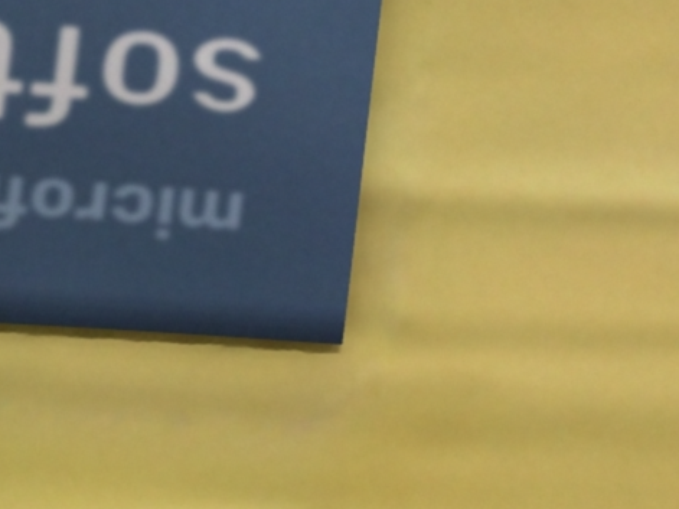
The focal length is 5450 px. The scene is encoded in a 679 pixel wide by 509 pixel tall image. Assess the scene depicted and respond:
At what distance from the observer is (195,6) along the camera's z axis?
21.84 inches

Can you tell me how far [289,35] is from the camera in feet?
1.818

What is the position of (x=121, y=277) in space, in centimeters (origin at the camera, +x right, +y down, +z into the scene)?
(-2.2, 0.2, 54.2)

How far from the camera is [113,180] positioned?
0.546 metres

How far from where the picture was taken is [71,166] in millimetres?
547

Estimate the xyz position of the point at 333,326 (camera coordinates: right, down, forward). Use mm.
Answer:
(-1, 7, 542)

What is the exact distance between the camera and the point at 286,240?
21.43 inches

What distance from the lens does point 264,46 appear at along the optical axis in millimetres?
553

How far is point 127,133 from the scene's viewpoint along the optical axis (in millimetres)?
549

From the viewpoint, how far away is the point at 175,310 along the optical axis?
54.1 cm

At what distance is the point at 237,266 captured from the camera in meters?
0.543

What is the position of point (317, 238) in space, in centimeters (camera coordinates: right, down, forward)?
(-0.2, -0.2, 54.5)

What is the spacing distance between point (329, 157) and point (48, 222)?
0.029 m
